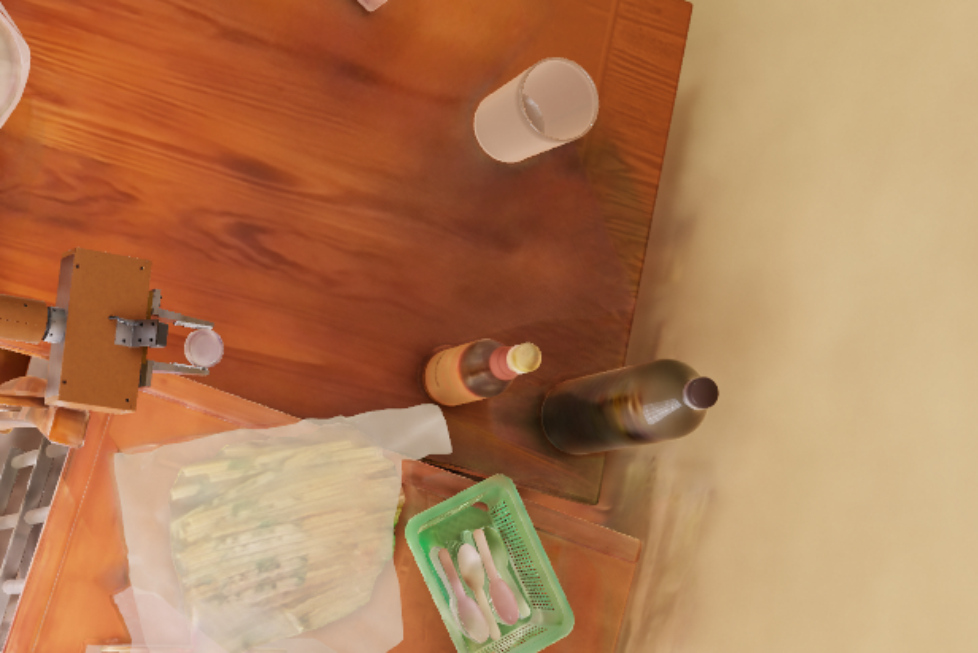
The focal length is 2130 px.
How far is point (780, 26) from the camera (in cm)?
271.5
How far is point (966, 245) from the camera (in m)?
2.13
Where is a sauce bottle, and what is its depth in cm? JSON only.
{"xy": [475, 366], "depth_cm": 245.6}
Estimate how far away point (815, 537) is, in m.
2.21
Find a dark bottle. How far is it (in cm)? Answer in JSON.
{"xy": [648, 394], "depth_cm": 238.8}
